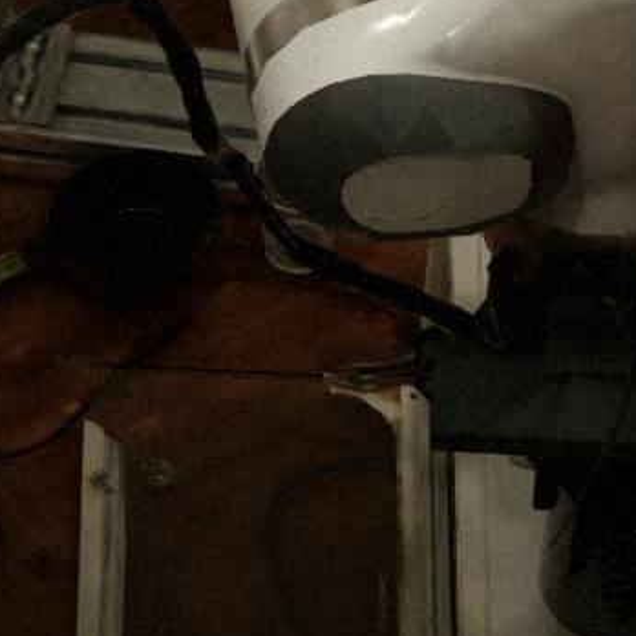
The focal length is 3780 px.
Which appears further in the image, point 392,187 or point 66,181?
point 66,181

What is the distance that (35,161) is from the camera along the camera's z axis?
208.7 cm

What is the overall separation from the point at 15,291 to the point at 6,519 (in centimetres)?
15.1

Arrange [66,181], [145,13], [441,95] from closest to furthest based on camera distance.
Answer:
1. [441,95]
2. [145,13]
3. [66,181]

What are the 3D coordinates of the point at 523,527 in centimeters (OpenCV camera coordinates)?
(9.3, 9.5, 171.9)

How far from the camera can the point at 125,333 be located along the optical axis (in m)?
2.038

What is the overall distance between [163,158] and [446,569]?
1.005ft

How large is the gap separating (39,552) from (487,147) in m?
0.667

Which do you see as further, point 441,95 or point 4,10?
point 4,10

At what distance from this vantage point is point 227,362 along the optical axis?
6.654ft

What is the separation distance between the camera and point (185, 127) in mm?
2085

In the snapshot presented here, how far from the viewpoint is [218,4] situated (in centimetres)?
218.8

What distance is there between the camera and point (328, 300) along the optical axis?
2.056 metres

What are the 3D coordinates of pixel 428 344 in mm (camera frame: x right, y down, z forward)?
(45, 11, 1551)

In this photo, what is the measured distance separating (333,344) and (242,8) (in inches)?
25.98

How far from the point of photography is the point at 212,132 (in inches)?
58.61

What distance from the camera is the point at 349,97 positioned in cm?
133.4
